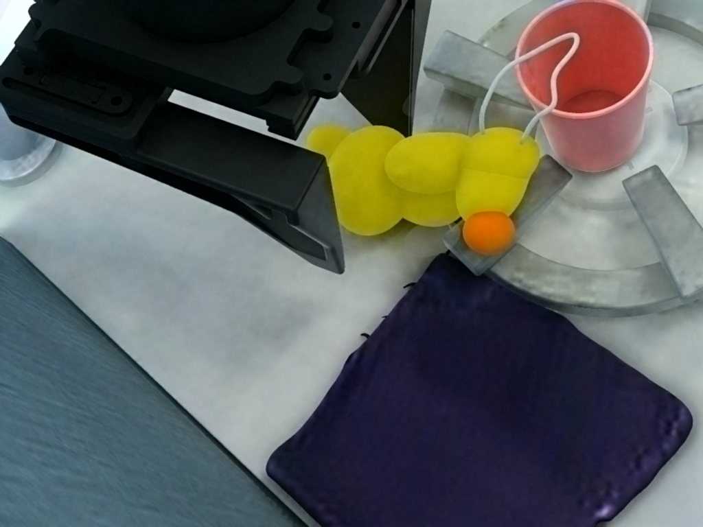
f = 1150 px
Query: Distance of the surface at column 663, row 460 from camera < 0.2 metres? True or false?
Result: False
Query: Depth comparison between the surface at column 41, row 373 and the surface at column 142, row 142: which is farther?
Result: The surface at column 142, row 142
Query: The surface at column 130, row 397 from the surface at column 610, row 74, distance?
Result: Roughly 0.195 metres
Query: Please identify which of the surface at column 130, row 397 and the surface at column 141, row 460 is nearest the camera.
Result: The surface at column 141, row 460
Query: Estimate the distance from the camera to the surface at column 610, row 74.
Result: Roughly 0.397 metres
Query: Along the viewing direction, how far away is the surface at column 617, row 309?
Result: Roughly 0.388 metres
